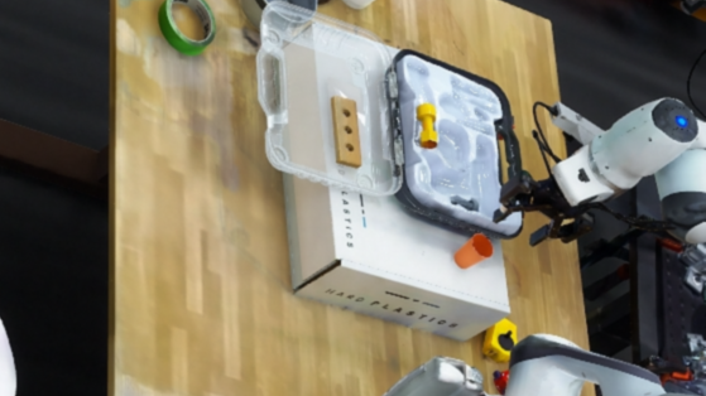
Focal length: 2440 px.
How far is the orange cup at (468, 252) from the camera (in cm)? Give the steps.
Physical size ≈ 5.9 cm
Opposite edges: (454, 259), (490, 242)
Size in the image = √((490 - 454)² + (259 - 242)²) = 40 px
Distance = focal length × physical size / size in the image = 2440 × 5.9 / 40 = 359.9 cm
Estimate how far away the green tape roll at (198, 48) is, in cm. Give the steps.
Physical size ≈ 9.7 cm
Opposite edges: (164, 0), (209, 44)
Size in the image = √((209 - 164)² + (44 - 0)²) = 63 px
Distance = focal length × physical size / size in the image = 2440 × 9.7 / 63 = 375.7 cm
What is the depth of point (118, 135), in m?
3.56
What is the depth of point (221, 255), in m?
3.56
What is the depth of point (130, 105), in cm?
360.7
